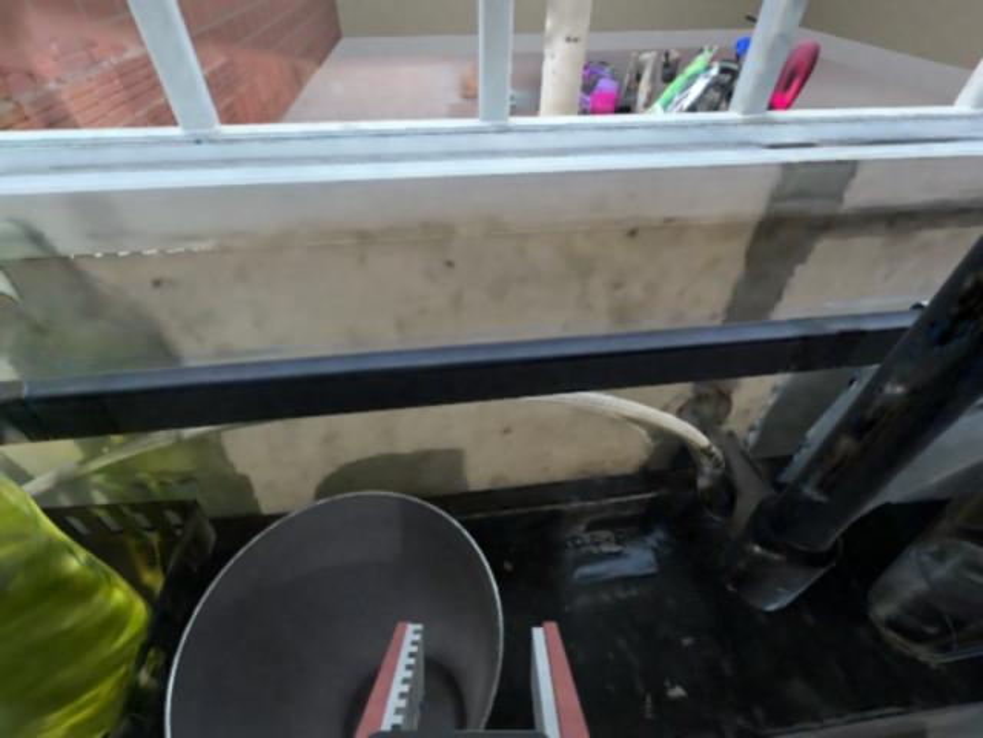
gripper to the black tube at (x=850, y=462): go left or go right? Use a full sentence.
Answer: To bring the tool in line with the black tube at (x=850, y=462), nudge it right.
Exercise: find the lateral displacement from the fingertips to the spot at (x=630, y=412). In cm, please. Use a full sentence.
Answer: To line the gripper up with the spot at (x=630, y=412), it needs to move 6.4 centimetres to the right.
If the gripper were to line up with the spot at (x=295, y=638), would it shift left or right? Use a full sentence.
Answer: Aligning the TCP with the spot at (x=295, y=638) requires a shift to the left.
How far should the hand move laterally to line up with the spot at (x=143, y=695)? In cm, please. Use a full sentence.
Answer: Seen from the wrist camera, the spot at (x=143, y=695) is offset from the fingertips by 11.8 centimetres to the left.
